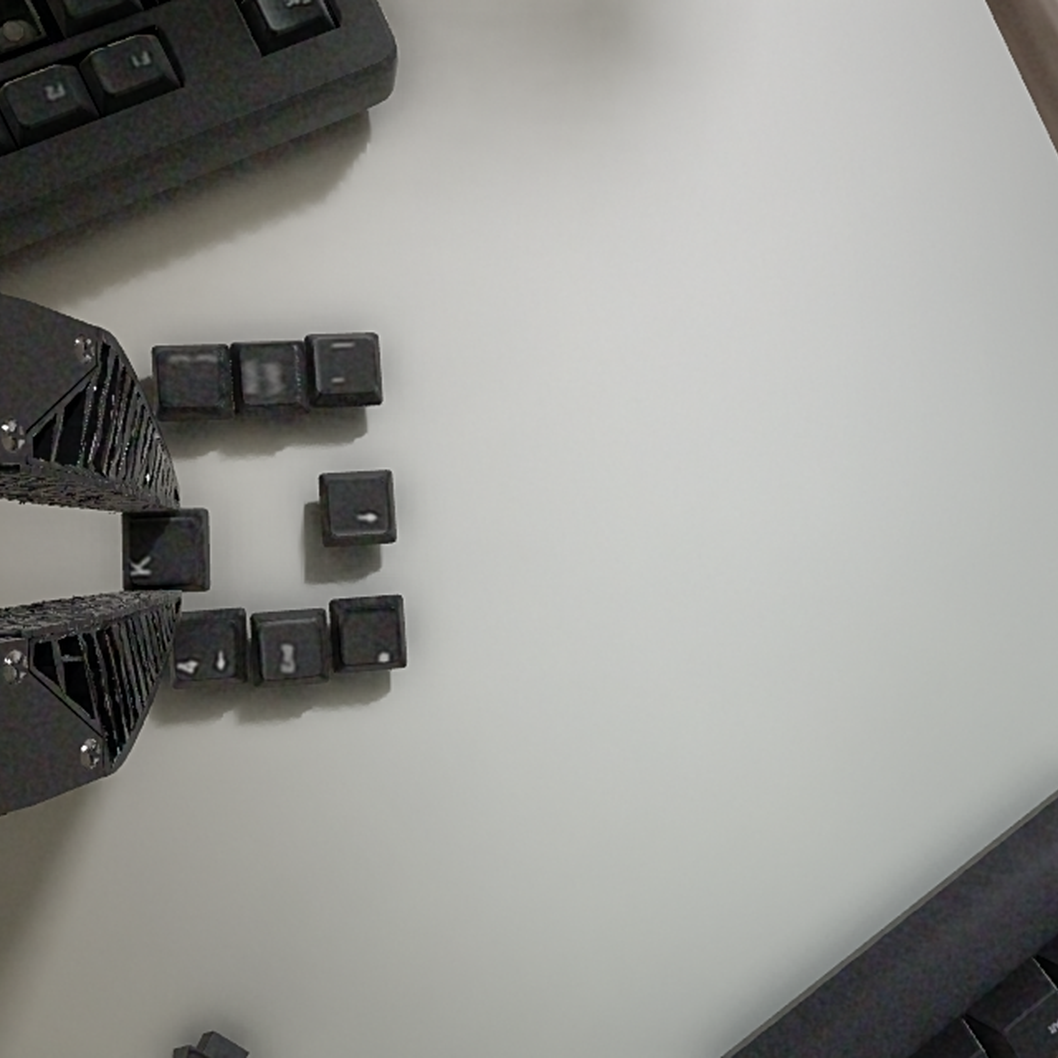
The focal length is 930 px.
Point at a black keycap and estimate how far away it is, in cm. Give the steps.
Pixel: (273, 387)
Endpoints: (267, 340), (272, 416)
Span in the image = √((272 - 267)² + (416 - 340)²) = 76 px
Actual span ≈ 1.8 cm
Distance from the camera = focal length · actual span / span in the image = 930 · 1.8 / 76 = 22.0 cm
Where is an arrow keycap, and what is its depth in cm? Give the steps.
Pixel: (366, 498)
Endpoints: (354, 471), (360, 545)
Span in the image = √((360 - 354)² + (545 - 471)²) = 74 px
Actual span ≈ 1.8 cm
Distance from the camera = focal length · actual span / span in the image = 930 · 1.8 / 74 = 22.6 cm
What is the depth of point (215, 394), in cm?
21.5
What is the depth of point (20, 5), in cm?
20.6
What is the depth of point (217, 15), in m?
0.20
